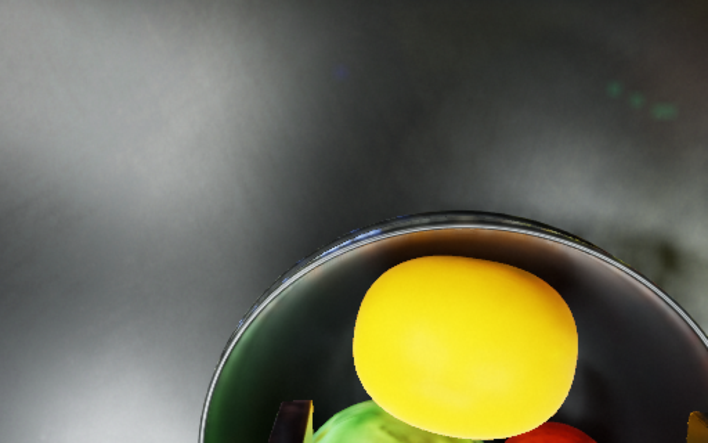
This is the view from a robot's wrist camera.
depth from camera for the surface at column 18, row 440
~11.7 in.

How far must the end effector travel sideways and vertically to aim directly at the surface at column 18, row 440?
Left 7.5 in; down 2.6 in.

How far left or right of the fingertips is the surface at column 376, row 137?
Left 1.1 in.

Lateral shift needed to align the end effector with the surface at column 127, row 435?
Left 5.5 in.

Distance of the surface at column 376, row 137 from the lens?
~10.6 in.

